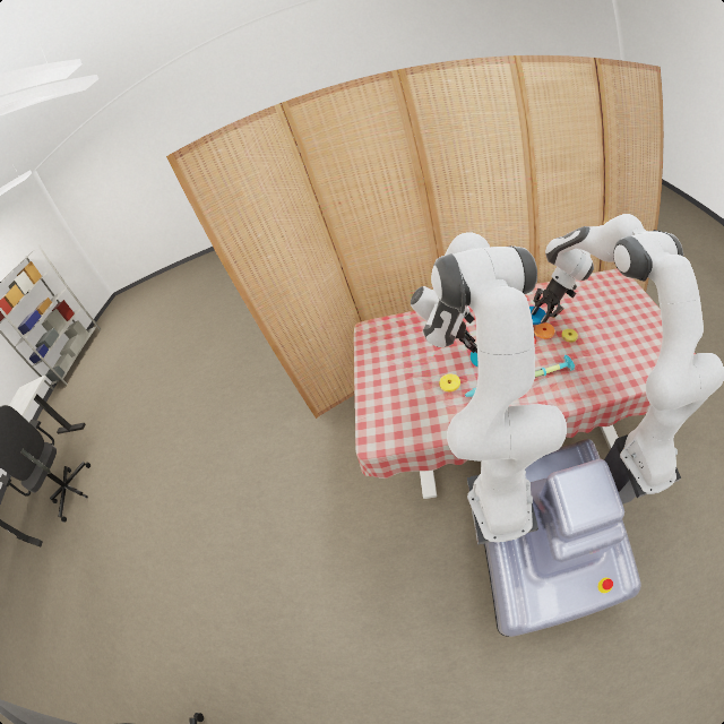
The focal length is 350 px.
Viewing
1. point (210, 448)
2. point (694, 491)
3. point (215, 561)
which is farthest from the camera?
point (210, 448)

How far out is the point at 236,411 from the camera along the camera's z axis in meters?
2.480

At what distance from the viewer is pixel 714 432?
1275 mm

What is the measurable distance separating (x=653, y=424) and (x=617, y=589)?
0.664 metres

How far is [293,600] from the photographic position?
4.773ft

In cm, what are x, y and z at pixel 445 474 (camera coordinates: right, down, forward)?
(43.3, 58.6, 173.4)

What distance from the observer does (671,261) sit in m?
0.546

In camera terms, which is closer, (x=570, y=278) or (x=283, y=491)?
(x=570, y=278)

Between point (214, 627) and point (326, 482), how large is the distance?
1.079 m

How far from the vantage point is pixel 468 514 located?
5.086 feet

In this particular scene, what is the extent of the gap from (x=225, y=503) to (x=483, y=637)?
5.339 feet

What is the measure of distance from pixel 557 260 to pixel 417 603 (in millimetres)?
1516

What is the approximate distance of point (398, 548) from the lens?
5.025 feet

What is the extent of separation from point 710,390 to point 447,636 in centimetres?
136.9

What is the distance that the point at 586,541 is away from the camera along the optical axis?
76.7cm

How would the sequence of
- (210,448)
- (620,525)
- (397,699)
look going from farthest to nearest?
(210,448) → (397,699) → (620,525)

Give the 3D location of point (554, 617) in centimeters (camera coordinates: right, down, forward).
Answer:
(66.2, 87.5, 85.4)

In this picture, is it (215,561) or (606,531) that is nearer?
(606,531)

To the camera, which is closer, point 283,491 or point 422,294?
point 422,294

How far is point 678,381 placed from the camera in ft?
1.822

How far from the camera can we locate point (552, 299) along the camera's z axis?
117.8 centimetres

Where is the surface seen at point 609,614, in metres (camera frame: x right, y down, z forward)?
(1.080, 1.105, 0.980)

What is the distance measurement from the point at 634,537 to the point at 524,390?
1.383 meters
